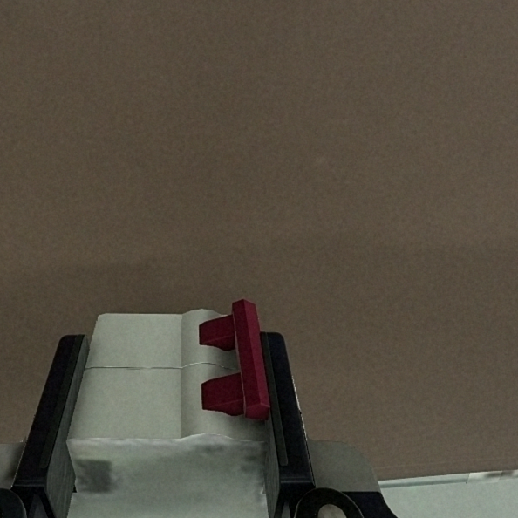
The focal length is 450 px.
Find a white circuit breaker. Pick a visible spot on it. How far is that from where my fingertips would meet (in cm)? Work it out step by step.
Where the fingertips would meet: pixel (173, 351), depth ≈ 12.2 cm
White circuit breaker: pixel (189, 396), depth ≈ 10.4 cm
Forward = object depth - fingertip depth = 10.4 - 12.2 = -1.8 cm
Right of the fingertips ≈ 0.5 cm
Down from the fingertips ≈ 0.5 cm
Straight-line distance = sqrt(forward^2 + right^2 + down^2) = sqrt((-1.8)^2 + 0.5^2 + 0.5^2) = 1.9 cm
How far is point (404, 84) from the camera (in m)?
0.134
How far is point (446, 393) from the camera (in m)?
0.225
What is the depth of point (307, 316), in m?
0.194
